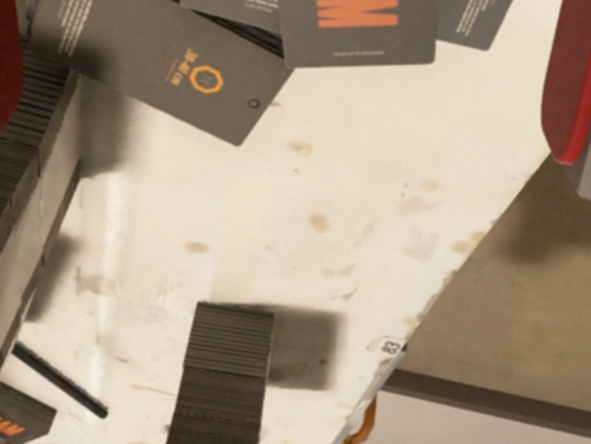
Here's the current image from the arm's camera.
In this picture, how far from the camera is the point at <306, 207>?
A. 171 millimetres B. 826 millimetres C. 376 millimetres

C

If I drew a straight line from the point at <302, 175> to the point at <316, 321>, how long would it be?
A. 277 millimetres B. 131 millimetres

B

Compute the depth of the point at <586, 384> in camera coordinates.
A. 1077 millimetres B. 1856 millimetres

B

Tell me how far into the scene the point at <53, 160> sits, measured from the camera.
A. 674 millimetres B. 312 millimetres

B

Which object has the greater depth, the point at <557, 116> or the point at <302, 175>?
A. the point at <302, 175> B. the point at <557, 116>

A

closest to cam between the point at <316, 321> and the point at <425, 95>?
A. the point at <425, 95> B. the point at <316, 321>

A

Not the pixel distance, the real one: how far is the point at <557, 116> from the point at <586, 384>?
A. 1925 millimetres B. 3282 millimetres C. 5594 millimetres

A

